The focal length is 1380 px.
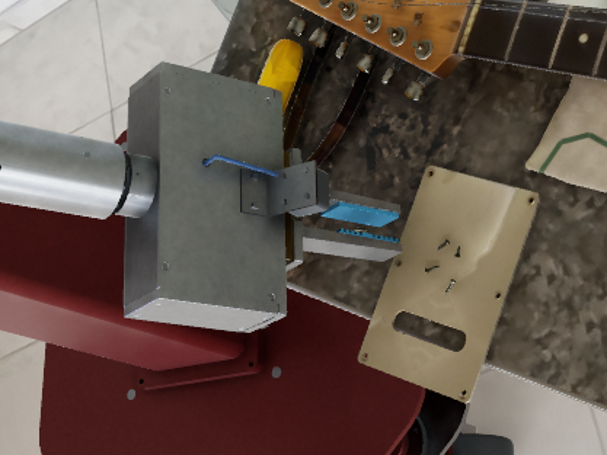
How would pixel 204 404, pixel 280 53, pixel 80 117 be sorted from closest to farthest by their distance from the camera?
pixel 280 53 → pixel 204 404 → pixel 80 117

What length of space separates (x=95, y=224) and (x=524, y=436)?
0.614 m

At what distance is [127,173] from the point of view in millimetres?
806

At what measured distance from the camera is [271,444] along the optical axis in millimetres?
1493

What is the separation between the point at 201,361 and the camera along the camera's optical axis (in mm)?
1550

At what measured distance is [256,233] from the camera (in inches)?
31.86

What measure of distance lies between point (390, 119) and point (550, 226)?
152mm

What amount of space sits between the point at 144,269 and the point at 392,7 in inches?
10.25

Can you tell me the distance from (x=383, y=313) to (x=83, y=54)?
59.32 inches

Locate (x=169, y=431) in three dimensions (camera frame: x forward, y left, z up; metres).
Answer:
(1.580, 0.150, -0.228)

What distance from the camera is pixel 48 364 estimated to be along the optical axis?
1719mm

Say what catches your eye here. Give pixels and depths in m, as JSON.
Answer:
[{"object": "beige cover plate", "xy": [441, 204], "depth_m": 0.904}, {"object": "guitar", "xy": [572, 38], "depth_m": 0.800}]

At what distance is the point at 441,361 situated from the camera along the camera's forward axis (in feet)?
2.868

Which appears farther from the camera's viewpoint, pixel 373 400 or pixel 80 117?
pixel 80 117

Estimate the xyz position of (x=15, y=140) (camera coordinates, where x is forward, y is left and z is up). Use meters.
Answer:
(0.743, 0.152, 0.047)

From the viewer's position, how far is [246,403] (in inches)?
60.12

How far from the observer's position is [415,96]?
904 millimetres

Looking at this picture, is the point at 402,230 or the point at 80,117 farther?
the point at 80,117
